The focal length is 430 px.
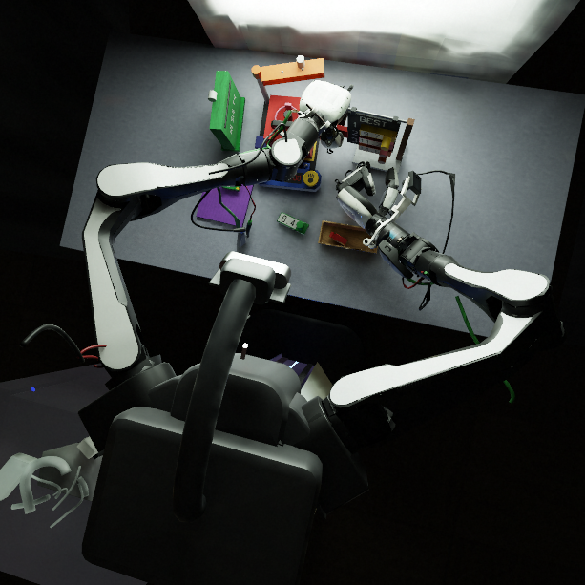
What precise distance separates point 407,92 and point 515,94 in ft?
0.82

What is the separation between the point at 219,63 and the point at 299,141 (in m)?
0.49

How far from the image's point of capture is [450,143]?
1016 millimetres

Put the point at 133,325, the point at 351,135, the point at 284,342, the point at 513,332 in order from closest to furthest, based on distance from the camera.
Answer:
the point at 513,332 → the point at 133,325 → the point at 351,135 → the point at 284,342

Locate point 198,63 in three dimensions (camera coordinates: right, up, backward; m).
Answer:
(-0.245, 0.593, -1.107)

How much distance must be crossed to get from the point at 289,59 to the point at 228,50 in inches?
6.41

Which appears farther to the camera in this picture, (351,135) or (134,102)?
(134,102)

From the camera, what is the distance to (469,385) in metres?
0.55

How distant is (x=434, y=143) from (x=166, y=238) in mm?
698

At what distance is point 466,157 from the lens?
3.312 feet

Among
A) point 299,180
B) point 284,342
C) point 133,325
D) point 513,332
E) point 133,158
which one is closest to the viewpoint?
point 513,332

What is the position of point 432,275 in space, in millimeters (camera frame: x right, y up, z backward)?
(252, 31, -771)

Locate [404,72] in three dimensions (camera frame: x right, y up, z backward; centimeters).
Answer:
(27.1, 53.6, -103.8)

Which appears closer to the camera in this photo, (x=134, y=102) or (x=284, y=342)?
(x=134, y=102)

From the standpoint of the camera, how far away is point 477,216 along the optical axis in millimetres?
999

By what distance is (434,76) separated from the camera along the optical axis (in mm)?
1029

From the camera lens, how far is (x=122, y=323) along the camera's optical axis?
622mm

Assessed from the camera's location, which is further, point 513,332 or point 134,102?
point 134,102

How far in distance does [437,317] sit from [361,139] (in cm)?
43.9

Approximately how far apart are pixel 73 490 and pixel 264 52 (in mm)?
1297

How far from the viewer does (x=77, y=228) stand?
3.689ft

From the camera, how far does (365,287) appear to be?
1.02 metres

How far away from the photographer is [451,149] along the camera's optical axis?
39.95 inches
